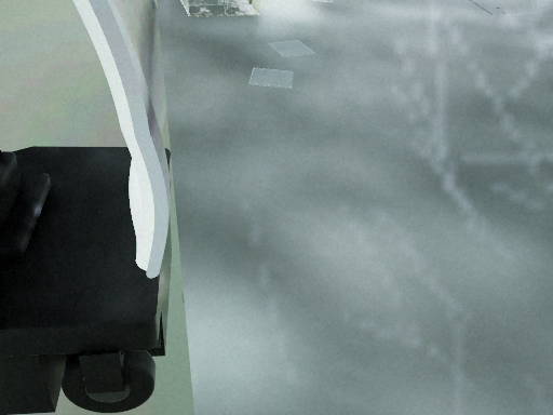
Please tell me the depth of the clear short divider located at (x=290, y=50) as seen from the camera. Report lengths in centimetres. 72.7
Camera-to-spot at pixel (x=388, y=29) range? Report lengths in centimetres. 83.0
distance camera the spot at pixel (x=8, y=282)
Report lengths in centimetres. 95.5
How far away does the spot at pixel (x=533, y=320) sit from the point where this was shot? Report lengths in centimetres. 36.7
